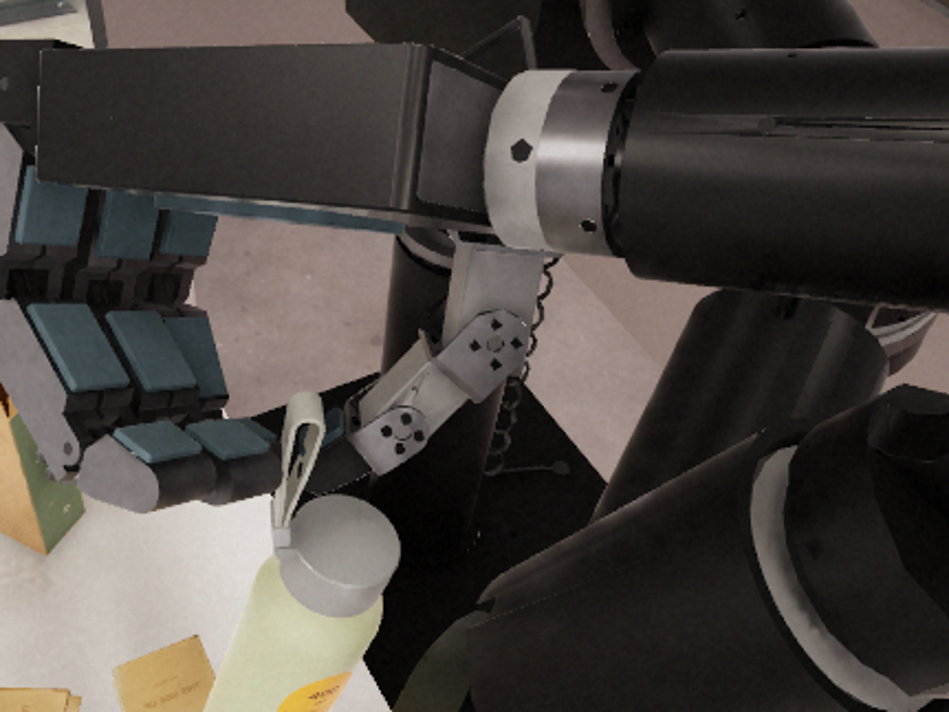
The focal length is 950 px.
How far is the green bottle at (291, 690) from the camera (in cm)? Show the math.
Physical size: about 5.5 cm
Edge pixels: (222, 662), (332, 707)
Size in the image = sqrt((332 - 222)^2 + (707 - 662)^2) = 119 px
Depth = focal length * physical size / size in the image = 950 * 5.5 / 119 = 43.9 cm
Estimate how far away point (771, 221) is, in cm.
18.4
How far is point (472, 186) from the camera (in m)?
0.22
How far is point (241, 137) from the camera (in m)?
0.22
